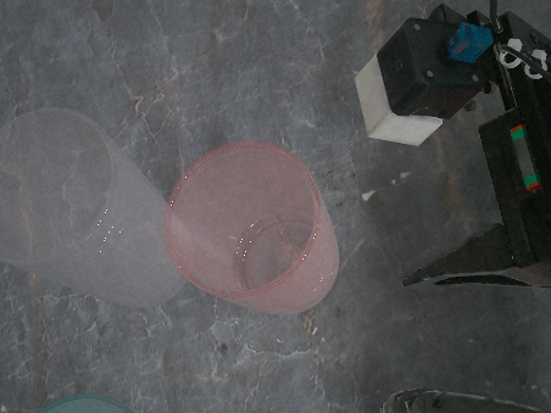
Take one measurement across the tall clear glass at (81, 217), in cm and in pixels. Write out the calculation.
Physical size: about 8.1 cm
Edges: (56, 282), (112, 140)
Size in the image = sqrt((112 - 56)^2 + (282 - 140)^2) = 153 px
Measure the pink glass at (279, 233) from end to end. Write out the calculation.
Physical size: about 9.9 cm
Edges: (172, 191), (338, 257)
Size in the image = sqrt((338 - 172)^2 + (257 - 191)^2) = 179 px
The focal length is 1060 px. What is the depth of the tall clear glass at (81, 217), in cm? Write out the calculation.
Depth = focal length * physical size / size in the image = 1060 * 8.1 / 153 = 56.1 cm
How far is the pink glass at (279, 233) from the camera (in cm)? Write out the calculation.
Depth = focal length * physical size / size in the image = 1060 * 9.9 / 179 = 58.6 cm
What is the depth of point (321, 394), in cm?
59.9
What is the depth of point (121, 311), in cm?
65.3
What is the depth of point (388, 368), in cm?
59.3
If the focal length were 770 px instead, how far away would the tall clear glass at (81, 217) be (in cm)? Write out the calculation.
Depth = focal length * physical size / size in the image = 770 * 8.1 / 153 = 40.8 cm
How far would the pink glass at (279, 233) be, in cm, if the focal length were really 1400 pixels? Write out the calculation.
Depth = focal length * physical size / size in the image = 1400 * 9.9 / 179 = 77.4 cm
